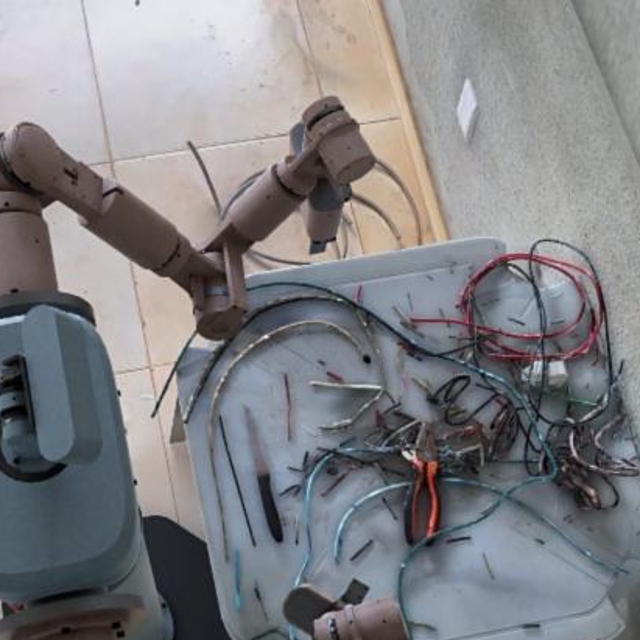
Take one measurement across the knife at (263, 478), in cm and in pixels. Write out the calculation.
Physical size ≈ 22.8 cm
Opposite edges: (246, 404), (278, 543)
Size in pixels = √((278 − 246)² + (543 − 404)²) = 143 px
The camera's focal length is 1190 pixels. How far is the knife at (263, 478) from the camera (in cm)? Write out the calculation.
Distance from the camera = focal length × physical size ÷ size in pixels = 1190 × 22.8 ÷ 143 = 189.7 cm
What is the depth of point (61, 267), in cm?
270.6
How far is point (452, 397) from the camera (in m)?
1.874
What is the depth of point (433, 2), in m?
2.507
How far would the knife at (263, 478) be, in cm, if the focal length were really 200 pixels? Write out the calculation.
Distance from the camera = focal length × physical size ÷ size in pixels = 200 × 22.8 ÷ 143 = 31.9 cm
